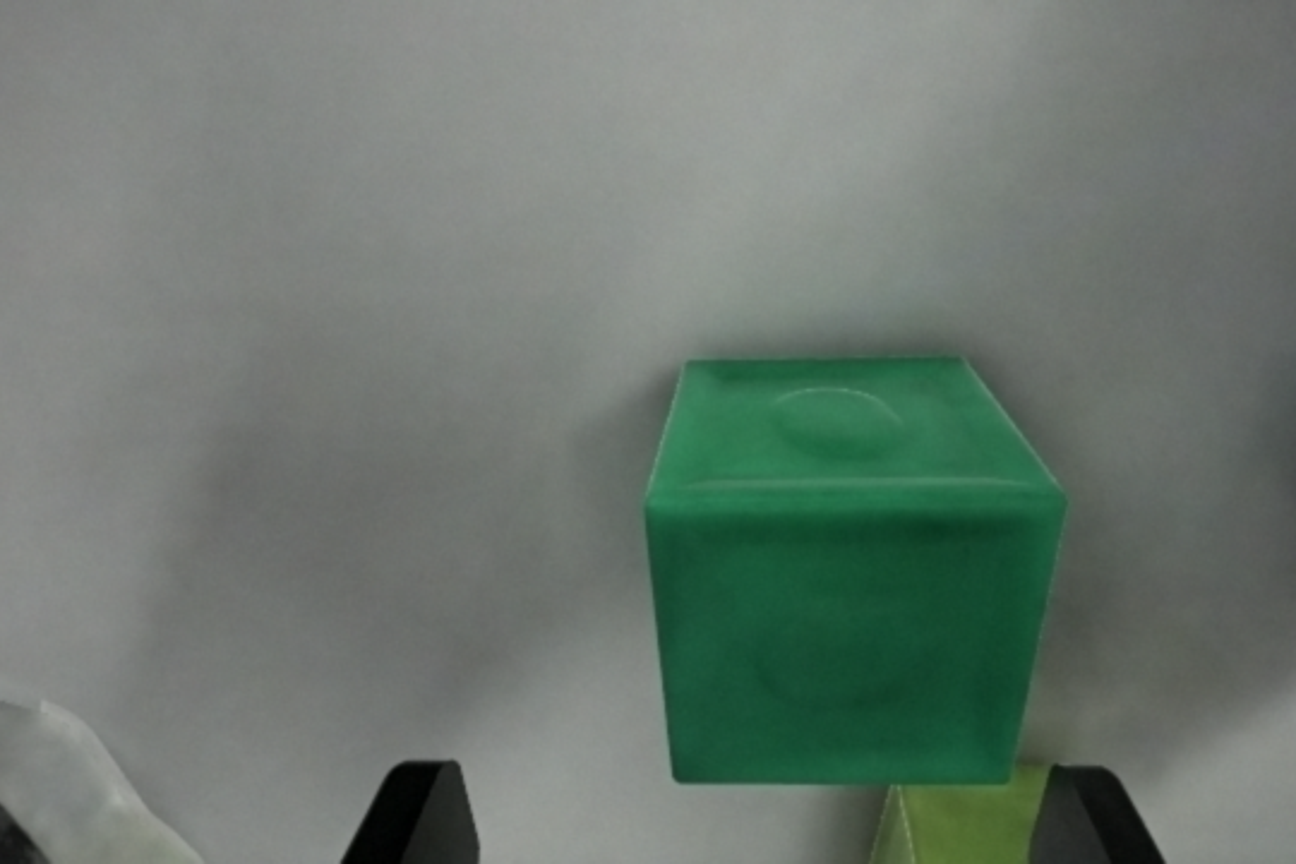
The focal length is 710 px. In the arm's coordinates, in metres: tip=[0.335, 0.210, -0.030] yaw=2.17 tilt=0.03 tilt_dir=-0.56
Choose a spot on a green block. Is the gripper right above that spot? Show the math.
Green block: at (879, 534)
Where the gripper would land: (750, 707)
Error right in the picture: about 0.017 m
Error up in the picture: about 0.032 m
Picture right, in the arm's axes = (cos(yaw), sin(yaw)) = (cos(2.17), sin(2.17)) = (-0.564, 0.826)
Picture up, in the arm's axes = (-sin(yaw), cos(yaw)) = (-0.826, -0.564)
Move = error right * picture right + error up * picture up = 0.017 * (-0.564, 0.826) + 0.032 * (-0.826, -0.564) = (-0.036, -0.004) m
Target = tip + move = (0.335, 0.210) + (-0.036, -0.004) = (0.299, 0.206) m
Distance to move = sqrt((-0.036)^2 + (-0.004)^2) = 0.036 m
Lined up (within 0.02 m)? 0.036 >= 0.02, so no
